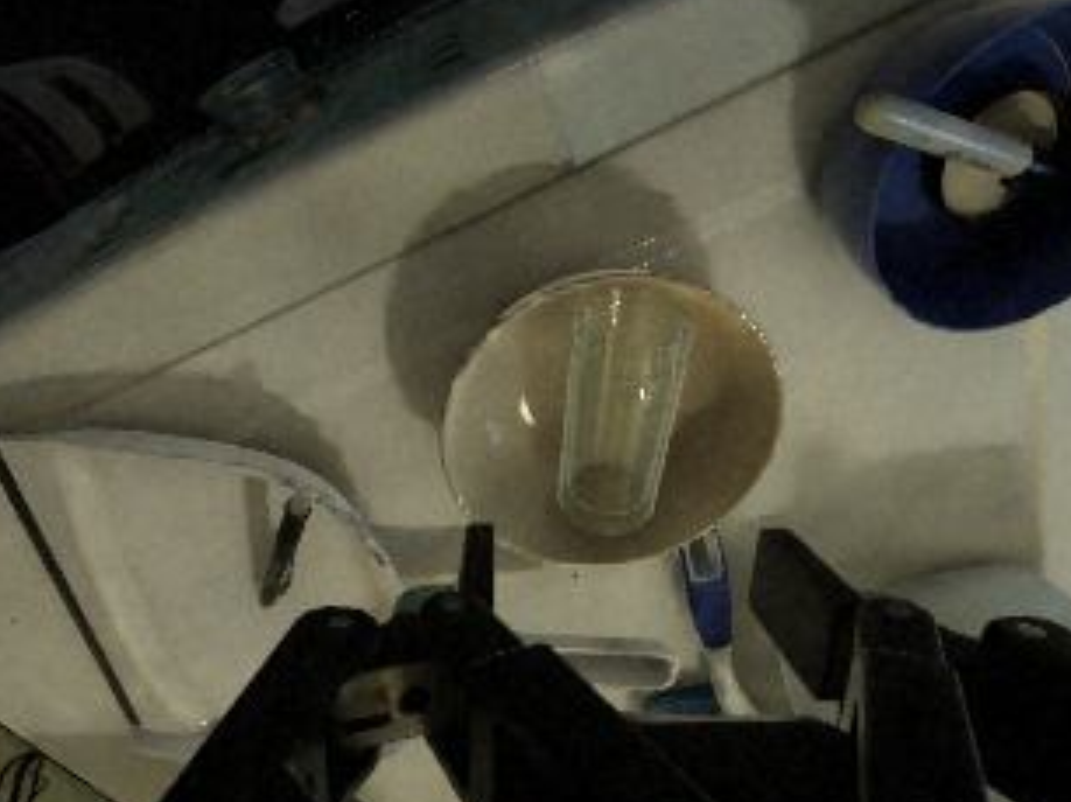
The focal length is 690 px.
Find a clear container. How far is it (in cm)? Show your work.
Position in the image: (610, 443)
Edges: (593, 531), (642, 287)
Size in the image = √((642 - 593)² + (531 - 287)²) = 249 px
Actual size ≈ 10.7 cm
Distance from the camera = focal length × actual size / size in the image = 690 × 10.7 / 249 = 29.7 cm
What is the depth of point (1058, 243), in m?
0.272
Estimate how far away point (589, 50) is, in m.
0.248
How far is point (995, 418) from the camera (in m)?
0.349
